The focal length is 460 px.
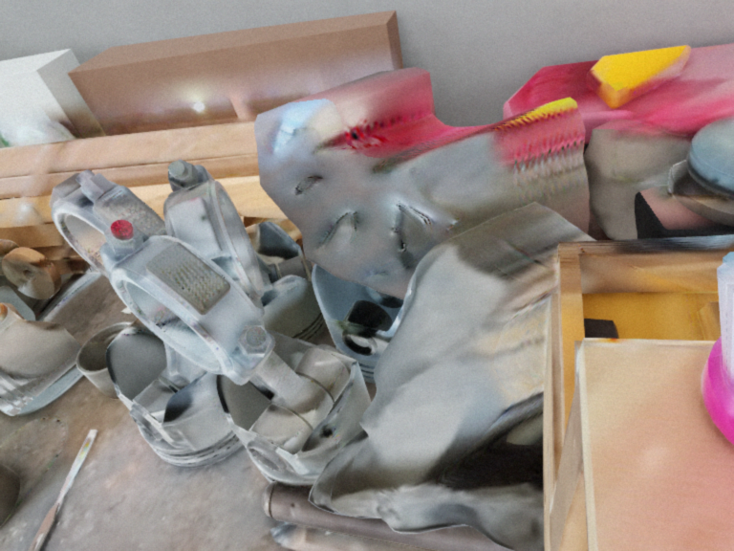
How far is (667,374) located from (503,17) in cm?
52.8

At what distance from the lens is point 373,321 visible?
1.149 ft

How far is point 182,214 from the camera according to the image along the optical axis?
228 mm

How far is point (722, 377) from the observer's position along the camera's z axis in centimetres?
10.0

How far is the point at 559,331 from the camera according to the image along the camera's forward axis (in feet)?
0.806

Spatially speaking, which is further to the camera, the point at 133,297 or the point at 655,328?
the point at 655,328

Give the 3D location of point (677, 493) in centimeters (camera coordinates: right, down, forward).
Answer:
(6.3, 4.4, 9.4)

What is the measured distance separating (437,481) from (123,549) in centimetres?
24.0

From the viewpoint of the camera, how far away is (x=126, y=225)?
0.203m

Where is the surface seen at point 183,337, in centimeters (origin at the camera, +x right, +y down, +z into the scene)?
(-10.0, 3.4, 25.2)

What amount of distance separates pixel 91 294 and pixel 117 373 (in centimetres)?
24.4

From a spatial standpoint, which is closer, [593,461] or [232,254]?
[593,461]

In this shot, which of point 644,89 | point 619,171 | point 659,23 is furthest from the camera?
point 659,23

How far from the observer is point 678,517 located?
0.091 metres

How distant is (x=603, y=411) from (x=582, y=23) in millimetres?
538

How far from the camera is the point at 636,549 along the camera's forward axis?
8.8cm

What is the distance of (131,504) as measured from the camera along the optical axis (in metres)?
0.352
